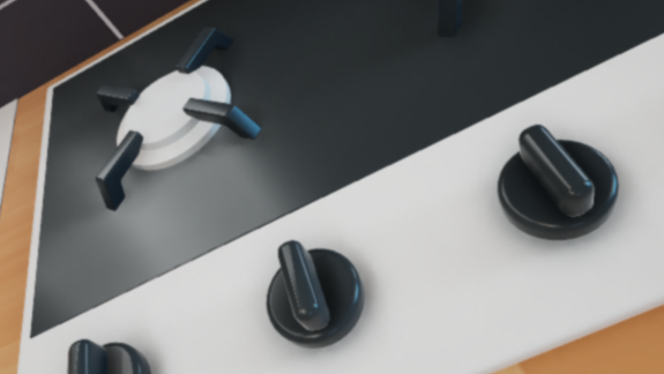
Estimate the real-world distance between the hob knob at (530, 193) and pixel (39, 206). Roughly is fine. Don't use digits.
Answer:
twenty-two centimetres
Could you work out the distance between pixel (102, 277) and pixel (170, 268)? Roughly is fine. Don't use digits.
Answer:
three centimetres
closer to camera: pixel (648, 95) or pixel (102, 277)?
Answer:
pixel (648, 95)
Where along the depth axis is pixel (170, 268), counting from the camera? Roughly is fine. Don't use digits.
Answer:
nineteen centimetres
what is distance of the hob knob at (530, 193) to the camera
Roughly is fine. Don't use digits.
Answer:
fifteen centimetres
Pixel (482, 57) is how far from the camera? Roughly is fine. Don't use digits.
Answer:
twenty centimetres
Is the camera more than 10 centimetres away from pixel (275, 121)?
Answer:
yep
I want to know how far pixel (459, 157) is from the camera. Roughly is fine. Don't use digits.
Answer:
eighteen centimetres
